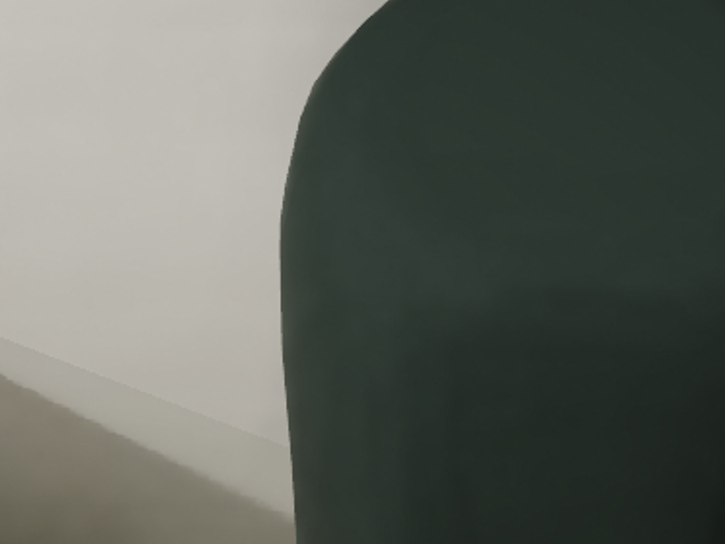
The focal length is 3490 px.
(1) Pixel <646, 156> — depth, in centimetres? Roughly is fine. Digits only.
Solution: 63
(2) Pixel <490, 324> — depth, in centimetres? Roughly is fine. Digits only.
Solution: 62
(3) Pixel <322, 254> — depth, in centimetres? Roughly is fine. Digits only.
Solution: 63
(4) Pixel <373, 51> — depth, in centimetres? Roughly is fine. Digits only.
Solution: 63
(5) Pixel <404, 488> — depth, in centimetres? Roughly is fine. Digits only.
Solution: 67
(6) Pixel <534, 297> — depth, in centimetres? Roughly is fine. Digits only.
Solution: 62
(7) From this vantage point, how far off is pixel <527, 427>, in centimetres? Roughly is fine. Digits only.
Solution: 65
